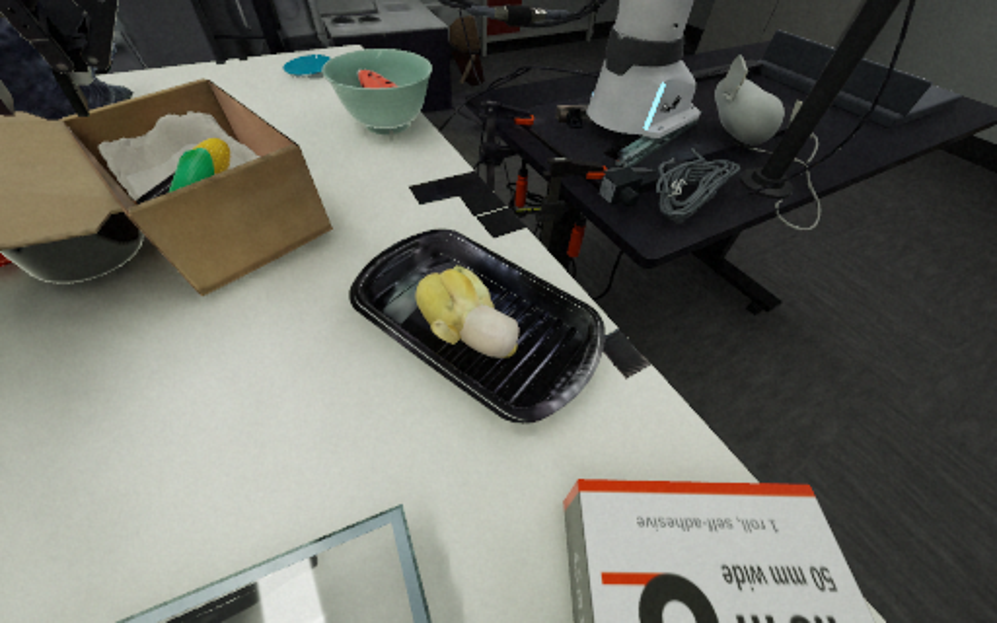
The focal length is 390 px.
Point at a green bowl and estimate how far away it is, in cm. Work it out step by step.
Position in the image: (411, 92)
Endpoints: (334, 91), (426, 91)
Size in pixels = 426 - 334 = 92 px
True size ≈ 13.5 cm
Distance = focal length * true size / size in pixels = 390 * 13.5 / 92 = 57.2 cm
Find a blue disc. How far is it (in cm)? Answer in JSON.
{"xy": [308, 63], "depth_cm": 82.3}
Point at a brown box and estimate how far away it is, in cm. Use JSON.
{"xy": [47, 199], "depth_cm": 32.0}
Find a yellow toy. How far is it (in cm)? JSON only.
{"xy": [443, 302], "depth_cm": 37.1}
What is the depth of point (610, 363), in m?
0.388
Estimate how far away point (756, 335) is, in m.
1.405
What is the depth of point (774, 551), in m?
0.238
